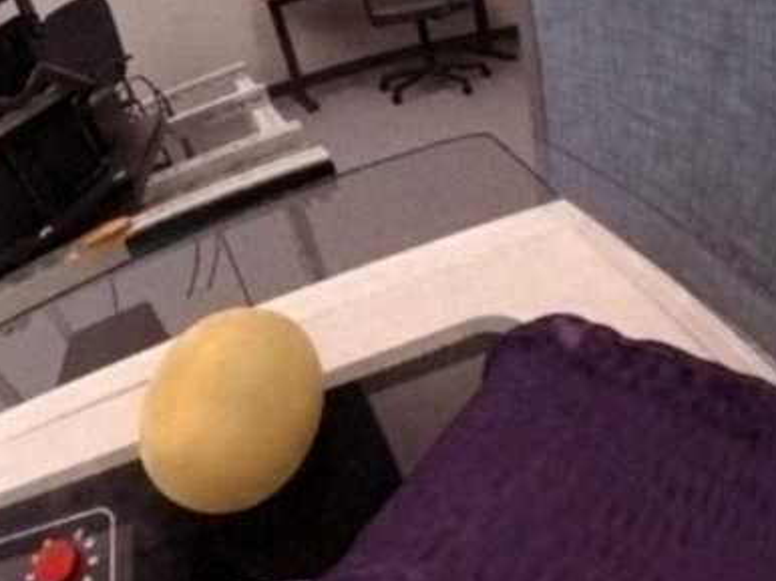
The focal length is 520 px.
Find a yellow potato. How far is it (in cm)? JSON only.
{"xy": [222, 407], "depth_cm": 8.6}
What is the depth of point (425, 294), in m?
0.145
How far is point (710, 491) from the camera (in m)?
0.056
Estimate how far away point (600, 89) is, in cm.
21.5
